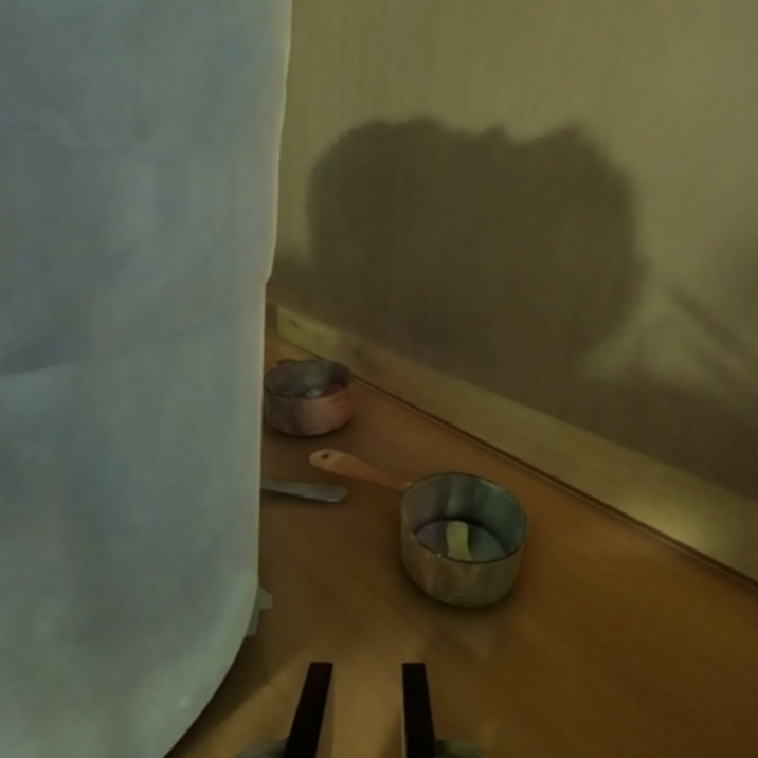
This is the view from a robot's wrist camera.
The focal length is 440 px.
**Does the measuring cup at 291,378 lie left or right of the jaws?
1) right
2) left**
2) left

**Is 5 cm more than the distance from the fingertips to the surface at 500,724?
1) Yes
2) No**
2) No

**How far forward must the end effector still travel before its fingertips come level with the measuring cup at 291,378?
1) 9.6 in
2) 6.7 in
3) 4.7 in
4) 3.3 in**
1) 9.6 in

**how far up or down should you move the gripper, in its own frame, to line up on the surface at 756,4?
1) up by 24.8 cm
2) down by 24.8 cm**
1) up by 24.8 cm

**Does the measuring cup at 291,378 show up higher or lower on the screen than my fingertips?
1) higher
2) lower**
1) higher

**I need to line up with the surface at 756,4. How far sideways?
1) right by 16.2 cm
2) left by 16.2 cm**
1) right by 16.2 cm

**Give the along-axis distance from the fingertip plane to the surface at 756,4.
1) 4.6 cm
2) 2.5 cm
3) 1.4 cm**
2) 2.5 cm

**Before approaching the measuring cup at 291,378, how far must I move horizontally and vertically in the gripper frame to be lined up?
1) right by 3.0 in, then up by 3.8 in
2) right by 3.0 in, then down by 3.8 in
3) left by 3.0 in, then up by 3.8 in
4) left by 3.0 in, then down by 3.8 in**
3) left by 3.0 in, then up by 3.8 in

